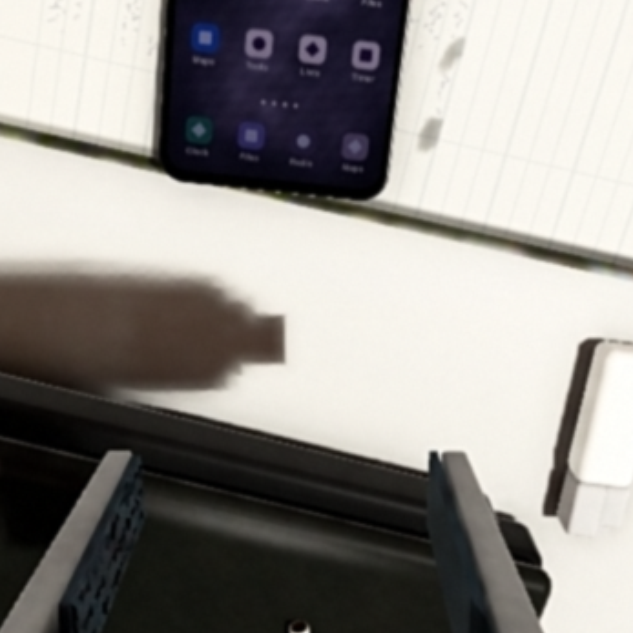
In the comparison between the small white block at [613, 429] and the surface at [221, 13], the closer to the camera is the surface at [221, 13].
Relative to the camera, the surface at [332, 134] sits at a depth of 23 cm.
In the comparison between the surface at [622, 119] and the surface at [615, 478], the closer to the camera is the surface at [622, 119].
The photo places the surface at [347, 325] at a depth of 28 cm.
